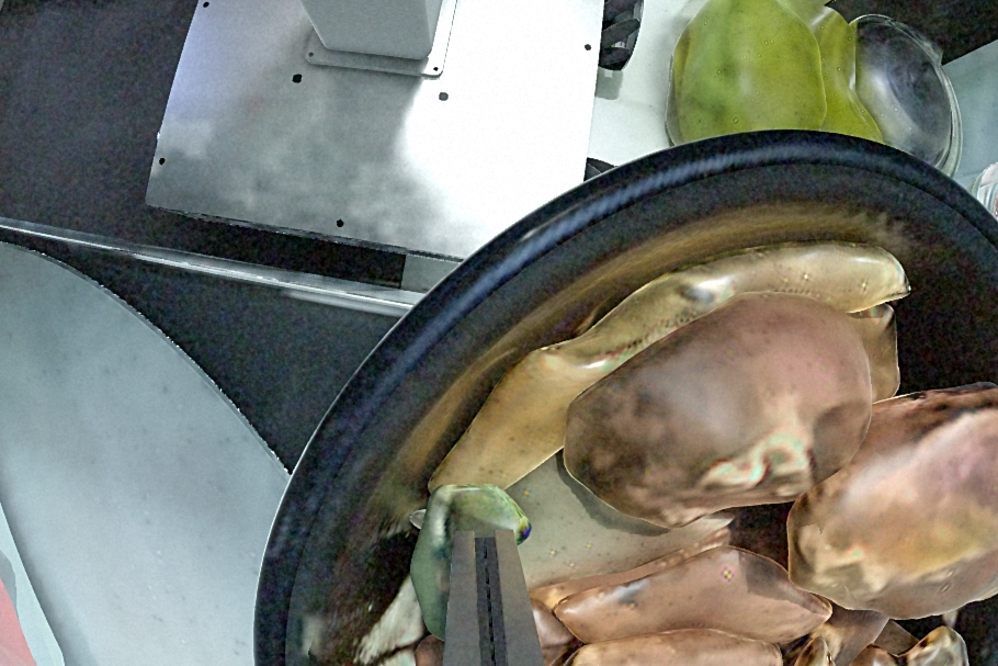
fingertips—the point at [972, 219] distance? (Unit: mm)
170 mm.

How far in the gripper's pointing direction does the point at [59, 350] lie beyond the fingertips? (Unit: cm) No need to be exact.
7 cm.

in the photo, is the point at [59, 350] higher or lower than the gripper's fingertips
Higher.

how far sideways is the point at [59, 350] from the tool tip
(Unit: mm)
155 mm left.

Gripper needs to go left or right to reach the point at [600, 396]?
Right.

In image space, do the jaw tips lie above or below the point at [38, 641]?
Above.

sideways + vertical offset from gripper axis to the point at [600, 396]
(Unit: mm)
25 mm right, then 40 mm up.

